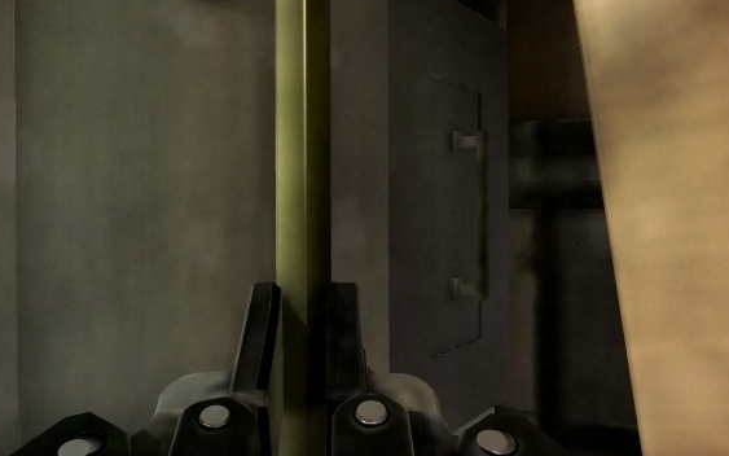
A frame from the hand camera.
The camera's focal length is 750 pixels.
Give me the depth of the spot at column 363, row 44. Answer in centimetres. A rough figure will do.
23
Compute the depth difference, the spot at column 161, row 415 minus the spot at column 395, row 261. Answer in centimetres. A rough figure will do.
-46
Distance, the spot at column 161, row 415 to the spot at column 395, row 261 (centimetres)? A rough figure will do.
46
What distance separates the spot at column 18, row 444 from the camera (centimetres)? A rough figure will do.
13
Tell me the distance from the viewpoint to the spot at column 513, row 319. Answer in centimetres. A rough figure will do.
92
